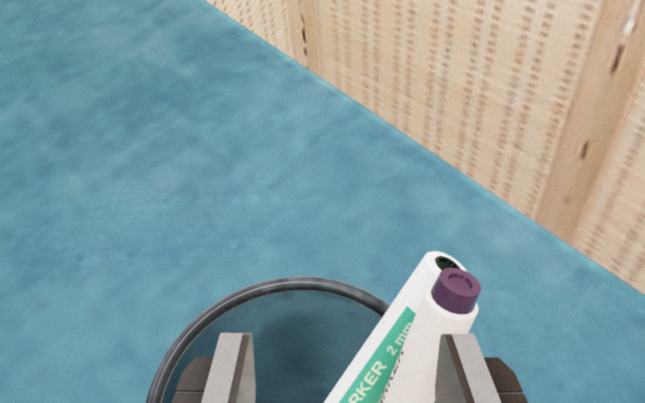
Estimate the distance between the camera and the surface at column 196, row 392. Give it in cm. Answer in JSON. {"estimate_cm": 12.1}
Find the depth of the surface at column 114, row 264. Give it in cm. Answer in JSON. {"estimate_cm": 33.3}
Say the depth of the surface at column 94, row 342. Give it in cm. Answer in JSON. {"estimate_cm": 30.1}
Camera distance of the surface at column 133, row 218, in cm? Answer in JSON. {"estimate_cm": 35.6}
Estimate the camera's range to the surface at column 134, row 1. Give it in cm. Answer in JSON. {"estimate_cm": 53.2}
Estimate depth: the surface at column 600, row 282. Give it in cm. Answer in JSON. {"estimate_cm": 30.3}
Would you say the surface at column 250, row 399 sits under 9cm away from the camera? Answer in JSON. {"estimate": false}
